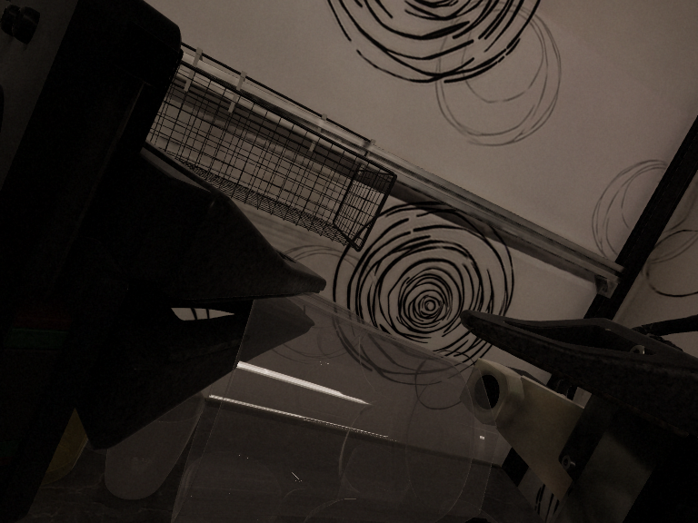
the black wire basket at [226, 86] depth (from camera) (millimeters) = 337
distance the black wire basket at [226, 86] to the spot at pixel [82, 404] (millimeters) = 314
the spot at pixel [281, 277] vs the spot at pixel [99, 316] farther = spot at pixel [281, 277]
